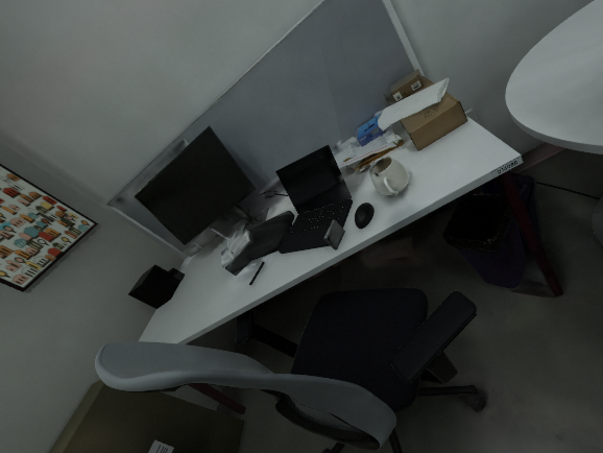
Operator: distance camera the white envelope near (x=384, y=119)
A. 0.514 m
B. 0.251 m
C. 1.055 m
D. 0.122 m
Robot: C
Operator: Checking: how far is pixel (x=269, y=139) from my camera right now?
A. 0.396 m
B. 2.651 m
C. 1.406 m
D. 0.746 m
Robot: C
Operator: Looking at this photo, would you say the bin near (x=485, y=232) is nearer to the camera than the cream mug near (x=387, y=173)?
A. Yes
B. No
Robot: B
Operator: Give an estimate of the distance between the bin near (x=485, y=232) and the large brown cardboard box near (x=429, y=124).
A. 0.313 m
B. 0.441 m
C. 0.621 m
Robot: C
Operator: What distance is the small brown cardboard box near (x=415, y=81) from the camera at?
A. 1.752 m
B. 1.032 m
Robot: B
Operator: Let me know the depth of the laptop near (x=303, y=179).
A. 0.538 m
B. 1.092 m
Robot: B
